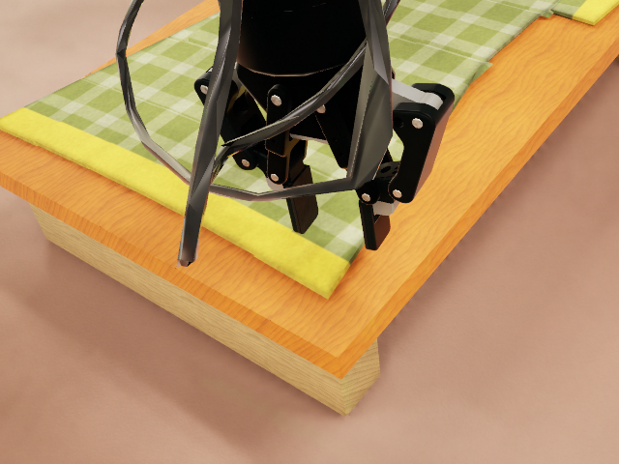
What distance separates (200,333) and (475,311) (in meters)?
0.200

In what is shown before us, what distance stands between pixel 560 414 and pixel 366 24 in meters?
0.365

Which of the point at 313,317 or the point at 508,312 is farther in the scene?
the point at 508,312

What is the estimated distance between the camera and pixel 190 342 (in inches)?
21.96

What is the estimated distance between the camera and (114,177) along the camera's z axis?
53.8 cm

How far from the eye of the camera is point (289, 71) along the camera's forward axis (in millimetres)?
338

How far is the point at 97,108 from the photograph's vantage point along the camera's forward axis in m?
0.606

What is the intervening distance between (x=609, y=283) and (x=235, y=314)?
0.278 metres

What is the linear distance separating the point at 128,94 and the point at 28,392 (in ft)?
0.882

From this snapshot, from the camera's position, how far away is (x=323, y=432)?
490mm

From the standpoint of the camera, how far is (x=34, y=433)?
1.697ft

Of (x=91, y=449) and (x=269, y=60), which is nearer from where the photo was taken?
(x=269, y=60)

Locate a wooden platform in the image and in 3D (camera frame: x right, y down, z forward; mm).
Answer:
(537,82), at (170, -112, 568)

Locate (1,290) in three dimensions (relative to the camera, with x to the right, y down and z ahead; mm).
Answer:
(-249, 47, 622)

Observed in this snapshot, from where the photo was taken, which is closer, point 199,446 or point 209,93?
point 209,93

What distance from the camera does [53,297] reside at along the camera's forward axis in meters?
0.609

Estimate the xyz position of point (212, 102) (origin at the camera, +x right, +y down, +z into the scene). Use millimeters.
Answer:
(-26, -34, 204)

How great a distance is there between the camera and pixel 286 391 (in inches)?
20.33
